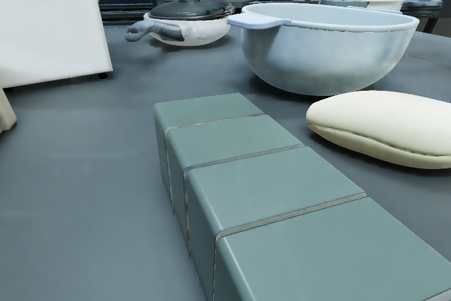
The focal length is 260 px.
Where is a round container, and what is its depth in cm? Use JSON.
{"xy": [344, 39], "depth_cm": 15.3}
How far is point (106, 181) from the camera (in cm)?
12.1
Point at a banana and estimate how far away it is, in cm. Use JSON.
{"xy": [387, 128], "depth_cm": 11.7}
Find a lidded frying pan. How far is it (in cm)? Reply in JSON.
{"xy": [160, 29], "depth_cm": 28.0}
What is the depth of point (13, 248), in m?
0.091
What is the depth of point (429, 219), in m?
0.103
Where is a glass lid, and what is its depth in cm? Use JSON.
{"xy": [204, 10], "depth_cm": 30.7}
